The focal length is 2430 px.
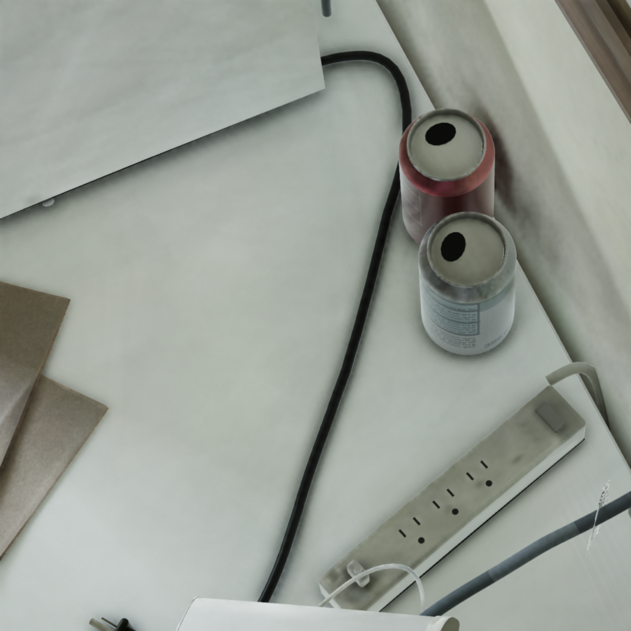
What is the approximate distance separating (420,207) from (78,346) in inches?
10.60

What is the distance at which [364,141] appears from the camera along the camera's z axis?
5.873 ft

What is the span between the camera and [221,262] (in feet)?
5.783

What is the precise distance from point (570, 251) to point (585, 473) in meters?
0.172

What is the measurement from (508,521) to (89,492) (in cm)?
29.3

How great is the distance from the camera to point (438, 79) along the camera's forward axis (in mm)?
1771

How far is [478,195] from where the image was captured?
167.0cm

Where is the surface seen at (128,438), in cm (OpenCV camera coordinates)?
(-13.2, 8.7, 171.8)

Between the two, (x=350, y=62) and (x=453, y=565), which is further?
(x=350, y=62)

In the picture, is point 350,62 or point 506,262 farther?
point 350,62

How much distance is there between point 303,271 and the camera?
1756 millimetres

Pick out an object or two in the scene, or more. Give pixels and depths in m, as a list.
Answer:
- white power strip (440, 531): 1.643 m
- brown napkin (41, 439): 1.720 m
- black power cord (366, 294): 1.738 m
- silver soda can (459, 291): 1.618 m
- grey power cord (498, 571): 1.466 m

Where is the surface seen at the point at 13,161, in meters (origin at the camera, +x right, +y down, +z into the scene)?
(-0.211, -0.107, 1.697)

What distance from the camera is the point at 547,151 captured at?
1.544 metres

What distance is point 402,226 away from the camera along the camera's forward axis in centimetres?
176.4

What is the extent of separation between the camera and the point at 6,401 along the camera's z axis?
5.671 ft

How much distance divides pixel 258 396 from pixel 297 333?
55mm

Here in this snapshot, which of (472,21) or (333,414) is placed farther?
(333,414)
